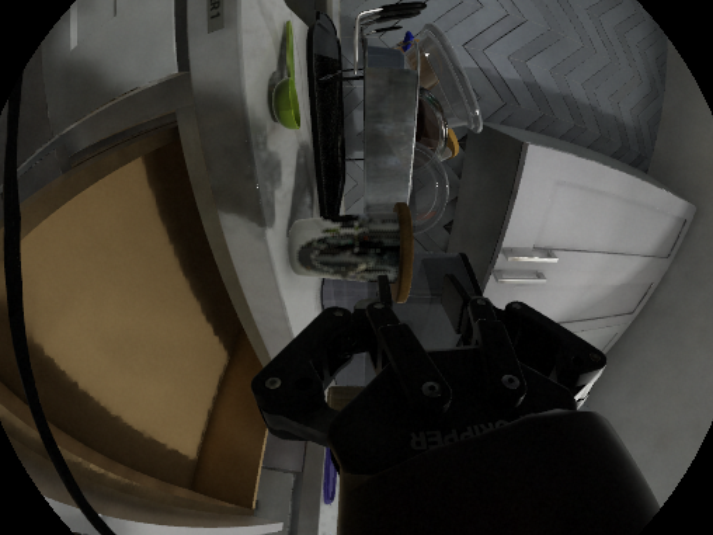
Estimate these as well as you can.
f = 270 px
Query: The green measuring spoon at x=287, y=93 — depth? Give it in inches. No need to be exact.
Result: roughly 6 inches
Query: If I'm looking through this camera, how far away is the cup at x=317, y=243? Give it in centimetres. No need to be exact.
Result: roughly 22 centimetres
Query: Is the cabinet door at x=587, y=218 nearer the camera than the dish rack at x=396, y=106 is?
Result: no
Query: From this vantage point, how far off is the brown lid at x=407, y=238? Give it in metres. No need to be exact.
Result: roughly 0.21 metres
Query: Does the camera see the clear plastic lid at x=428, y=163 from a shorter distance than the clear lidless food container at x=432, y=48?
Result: no
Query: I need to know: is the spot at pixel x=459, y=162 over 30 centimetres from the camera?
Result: yes
